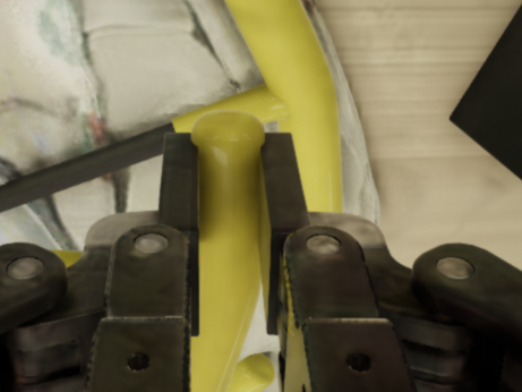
The yellow hex key at (292, 76), left of the hand or right of it?
[A] left [B] right
B

What is the forward (approach-axis) distance from the jaw tips to the yellow hex key at (292, 76)?
[A] 4 cm [B] 8 cm
B

